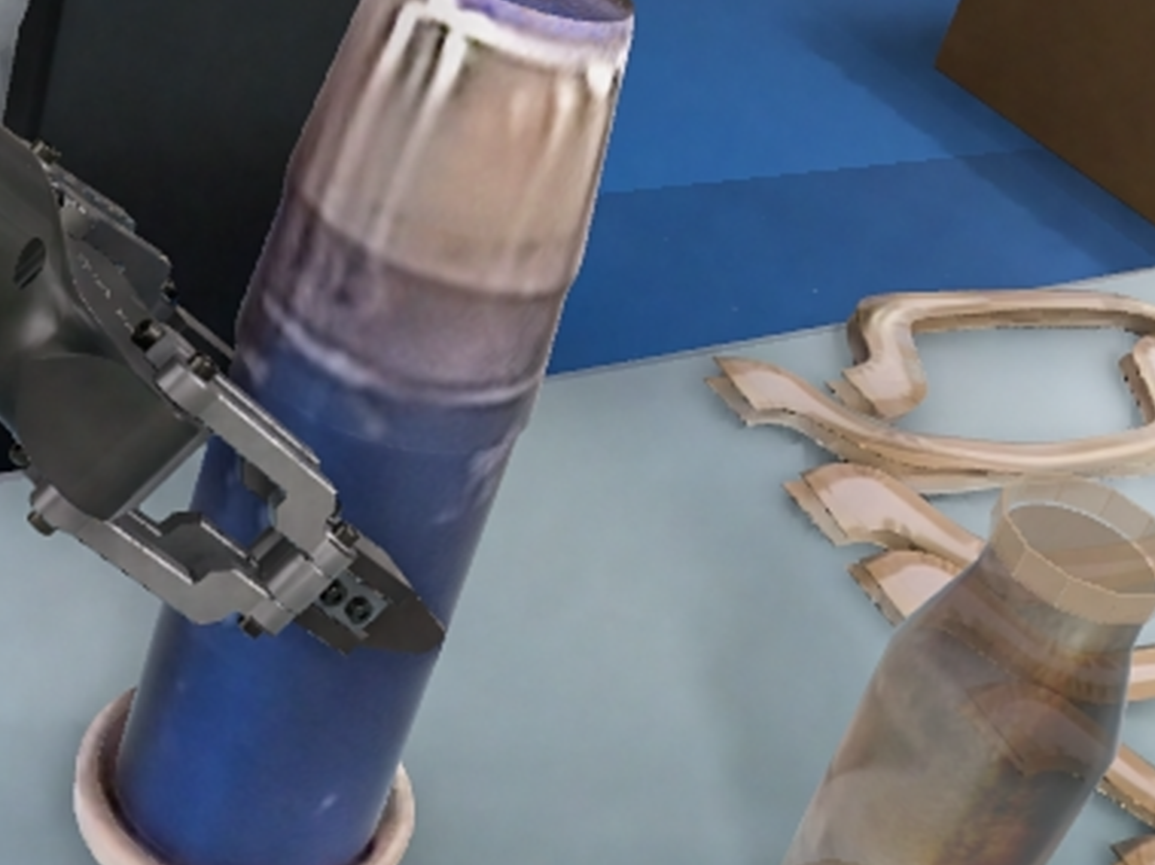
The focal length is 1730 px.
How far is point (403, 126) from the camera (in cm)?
32.7
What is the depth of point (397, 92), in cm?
32.6
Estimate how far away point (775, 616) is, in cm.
61.3
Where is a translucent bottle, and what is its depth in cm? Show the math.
Position in the image: (1016, 769)
Opposite edges: (859, 698), (1083, 810)
Size in pixels = sqrt((1083 - 859)^2 + (810 - 698)^2) = 250 px
Actual size ≈ 6.2 cm
Distance = focal length * actual size / size in pixels = 1730 * 6.2 / 250 = 42.9 cm
